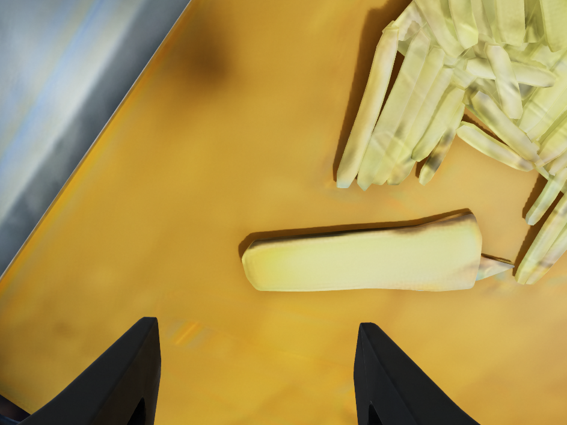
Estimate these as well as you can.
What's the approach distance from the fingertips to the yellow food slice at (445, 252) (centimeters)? 6.5 centimeters.
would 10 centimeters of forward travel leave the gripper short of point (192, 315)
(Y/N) N.
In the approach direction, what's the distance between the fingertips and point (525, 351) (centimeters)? 6.2 centimeters.
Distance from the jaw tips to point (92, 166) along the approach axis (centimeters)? 8.7 centimeters.
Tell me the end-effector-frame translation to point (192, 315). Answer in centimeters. 2.6 centimeters left, then 6.2 centimeters down, then 7.9 centimeters forward.
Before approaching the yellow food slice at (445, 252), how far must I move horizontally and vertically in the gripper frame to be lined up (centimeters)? 6.0 centimeters right, then 2.3 centimeters down.
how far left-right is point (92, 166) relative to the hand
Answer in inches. 2.3 inches left.
